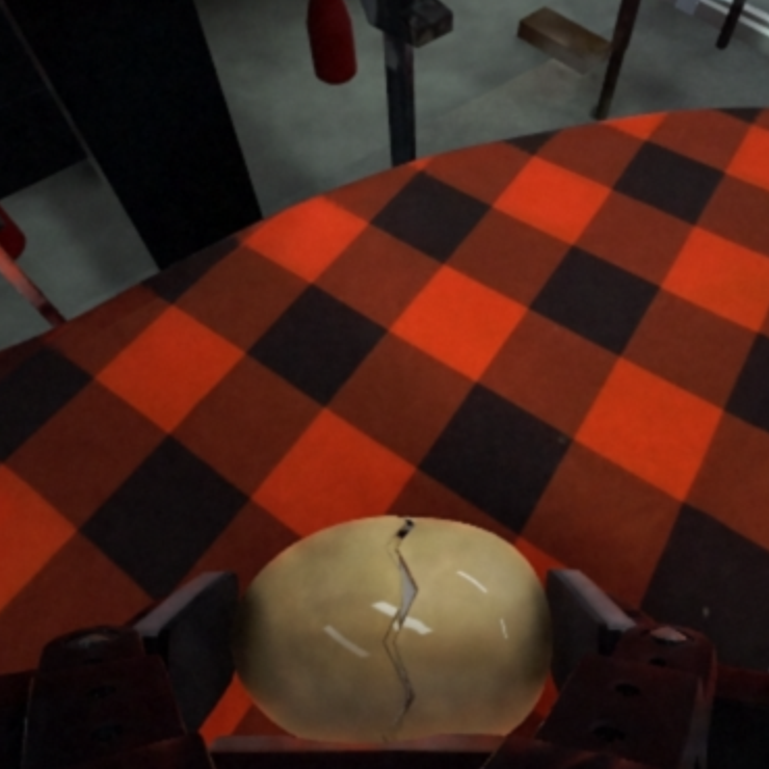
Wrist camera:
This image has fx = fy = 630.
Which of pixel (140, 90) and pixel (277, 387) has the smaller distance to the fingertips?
Pixel (277, 387).

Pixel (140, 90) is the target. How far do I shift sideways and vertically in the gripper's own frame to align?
Left by 137 mm and up by 205 mm.

